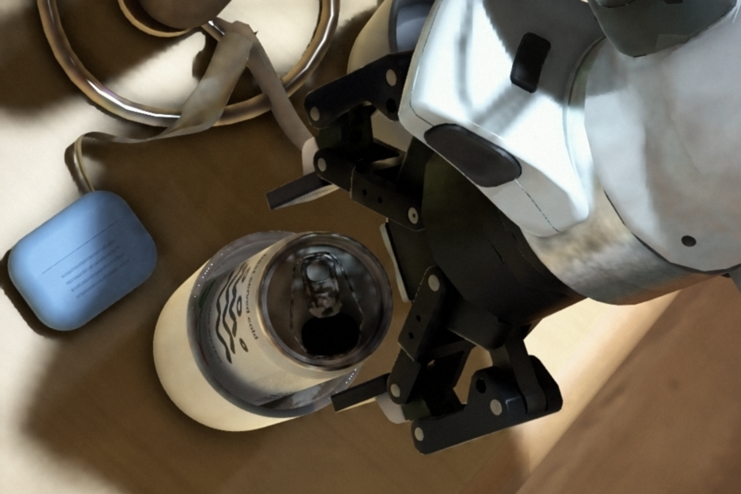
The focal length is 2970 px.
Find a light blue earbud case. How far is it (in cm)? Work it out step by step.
Location: (112, 254)
Opposite edges: (25, 300), (138, 220)
Size in the image = sqrt((138 - 25)**2 + (300 - 220)**2) = 138 px
Physical size ~ 5.9 cm
Distance from the camera = focal length * physical size / size in the image = 2970 * 5.9 / 138 = 127.0 cm
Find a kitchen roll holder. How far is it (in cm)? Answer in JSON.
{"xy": [53, 28], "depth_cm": 128.0}
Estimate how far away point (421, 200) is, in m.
1.068
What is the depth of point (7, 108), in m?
1.278
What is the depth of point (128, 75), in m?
1.295
